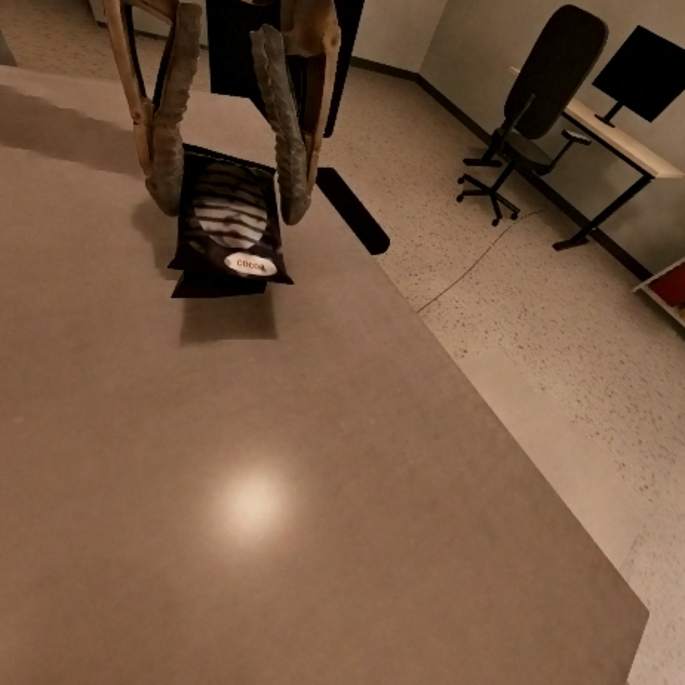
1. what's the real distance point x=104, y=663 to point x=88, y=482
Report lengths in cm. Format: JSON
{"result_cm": 6.8}
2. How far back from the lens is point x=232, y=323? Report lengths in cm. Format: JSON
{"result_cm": 19.7}
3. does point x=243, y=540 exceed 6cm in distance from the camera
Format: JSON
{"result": true}
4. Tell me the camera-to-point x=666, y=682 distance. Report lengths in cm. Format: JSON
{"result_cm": 92.8}
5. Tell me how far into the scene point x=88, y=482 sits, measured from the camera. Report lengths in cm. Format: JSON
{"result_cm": 12.8}
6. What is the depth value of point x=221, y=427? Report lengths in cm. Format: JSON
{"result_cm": 15.8}
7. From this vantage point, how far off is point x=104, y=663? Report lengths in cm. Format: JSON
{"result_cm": 10.0}
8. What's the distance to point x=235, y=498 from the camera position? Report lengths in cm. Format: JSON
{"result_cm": 14.1}
